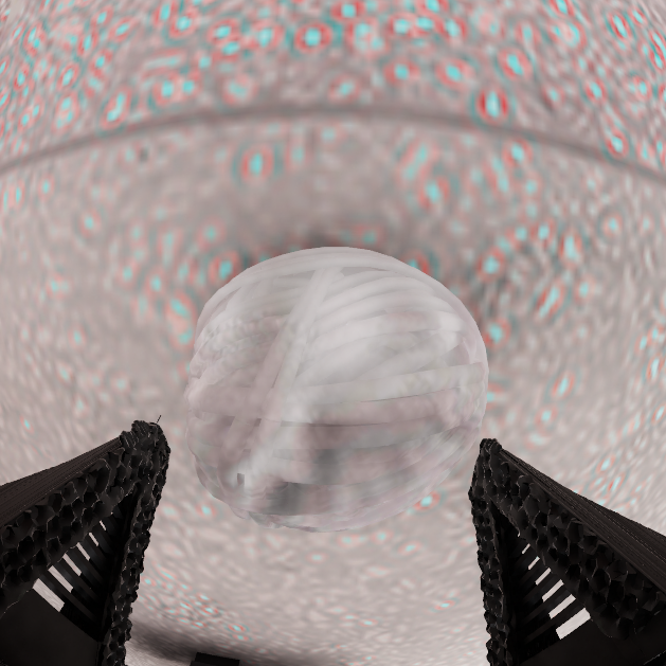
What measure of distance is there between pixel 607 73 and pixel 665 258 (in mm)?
86

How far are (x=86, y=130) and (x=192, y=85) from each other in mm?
49

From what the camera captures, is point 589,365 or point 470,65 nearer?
point 470,65

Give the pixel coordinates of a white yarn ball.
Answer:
(364, 376)

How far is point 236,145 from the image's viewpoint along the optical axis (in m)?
0.11

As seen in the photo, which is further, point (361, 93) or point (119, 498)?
point (361, 93)

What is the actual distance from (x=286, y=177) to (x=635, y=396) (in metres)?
0.18

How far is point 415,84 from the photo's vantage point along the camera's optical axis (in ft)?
0.34

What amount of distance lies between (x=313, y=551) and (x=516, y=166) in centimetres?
19.1

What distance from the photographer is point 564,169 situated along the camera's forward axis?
0.11m

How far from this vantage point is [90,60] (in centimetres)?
9.7

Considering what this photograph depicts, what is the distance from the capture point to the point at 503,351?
0.13 m

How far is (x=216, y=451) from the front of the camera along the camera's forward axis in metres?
0.06

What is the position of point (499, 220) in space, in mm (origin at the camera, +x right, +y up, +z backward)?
(59, 40, -115)

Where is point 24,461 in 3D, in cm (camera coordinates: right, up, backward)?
(-18.4, -7.5, -15.2)

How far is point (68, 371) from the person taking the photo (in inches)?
5.29

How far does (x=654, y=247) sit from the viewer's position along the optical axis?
0.374 feet
